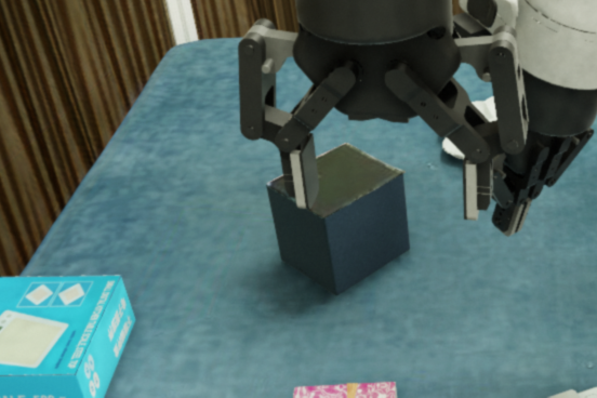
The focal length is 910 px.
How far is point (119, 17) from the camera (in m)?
1.50
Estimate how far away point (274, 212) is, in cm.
92.1
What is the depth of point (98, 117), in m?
1.51
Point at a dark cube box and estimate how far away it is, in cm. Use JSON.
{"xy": [343, 221], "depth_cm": 87.0}
